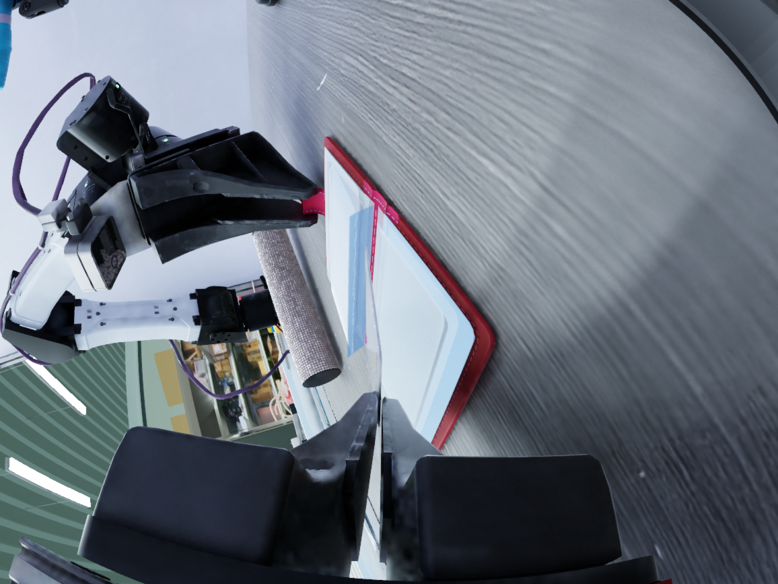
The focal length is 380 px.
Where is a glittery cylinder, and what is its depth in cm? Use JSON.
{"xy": [313, 364], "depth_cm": 32.3}
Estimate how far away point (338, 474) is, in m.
0.07
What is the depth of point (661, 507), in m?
0.06
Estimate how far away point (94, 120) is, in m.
0.20
